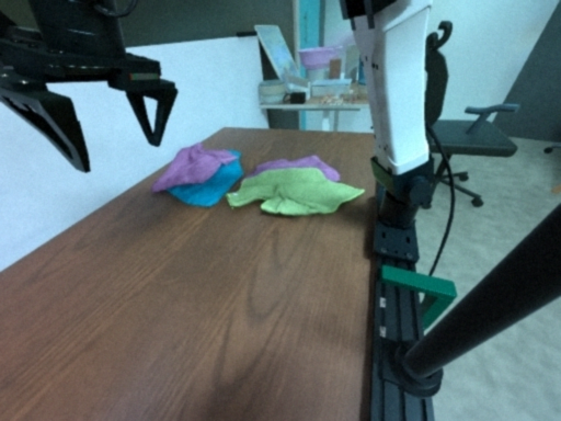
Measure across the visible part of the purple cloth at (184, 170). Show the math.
Real size ≈ 24.0 cm
Edge pixels: (154, 192), (214, 150)
Size in the image = √((214 − 154)² + (192 − 150)²) = 73 px
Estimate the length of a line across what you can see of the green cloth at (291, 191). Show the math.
Real size ≈ 34.3 cm
Edge pixels: (238, 191), (363, 191)
Size in the image = 363 − 238 = 125 px
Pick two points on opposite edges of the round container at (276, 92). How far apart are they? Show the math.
Real size ≈ 15.0 cm
Edge pixels: (261, 92), (284, 89)
Size in the image = √((284 − 261)² + (92 − 89)²) = 23 px
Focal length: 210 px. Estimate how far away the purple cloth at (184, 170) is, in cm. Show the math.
Distance from the camera = focal length × real size / size in the image = 210 × 24.0 / 73 = 69.0 cm
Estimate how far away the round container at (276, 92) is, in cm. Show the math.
Distance from the camera = focal length × real size / size in the image = 210 × 15.0 / 23 = 137.0 cm
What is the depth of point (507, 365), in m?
0.817
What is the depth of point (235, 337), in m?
0.304
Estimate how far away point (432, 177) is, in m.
0.317
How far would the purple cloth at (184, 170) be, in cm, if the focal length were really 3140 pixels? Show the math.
Distance from the camera = focal length × real size / size in the image = 3140 × 24.0 / 73 = 1032.3 cm
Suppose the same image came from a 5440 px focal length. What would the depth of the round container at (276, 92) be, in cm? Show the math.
Distance from the camera = focal length × real size / size in the image = 5440 × 15.0 / 23 = 3547.8 cm
